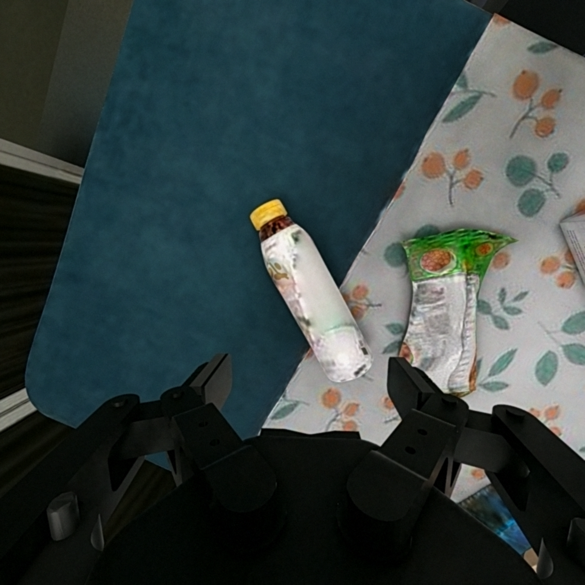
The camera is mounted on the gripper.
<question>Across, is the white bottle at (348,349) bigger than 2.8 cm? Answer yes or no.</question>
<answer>yes</answer>
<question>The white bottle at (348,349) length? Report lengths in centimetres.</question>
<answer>19.5</answer>
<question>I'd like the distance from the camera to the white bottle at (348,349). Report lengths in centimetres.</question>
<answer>28.6</answer>
